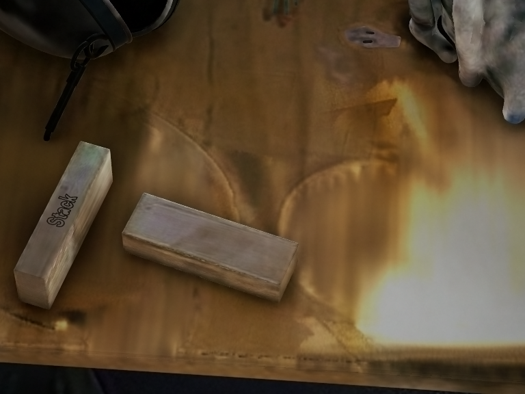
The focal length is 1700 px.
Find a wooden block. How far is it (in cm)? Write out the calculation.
Location: (247, 249)
Opposite edges: (129, 220), (291, 274)
Apparent size = √((291 - 129)² + (274 - 220)²) = 171 px
True size ≈ 7.7 cm
Depth = focal length × true size / apparent size = 1700 × 7.7 / 171 = 76.5 cm
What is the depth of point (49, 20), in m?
0.80
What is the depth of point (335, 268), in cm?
76.4
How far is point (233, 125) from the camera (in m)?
0.81
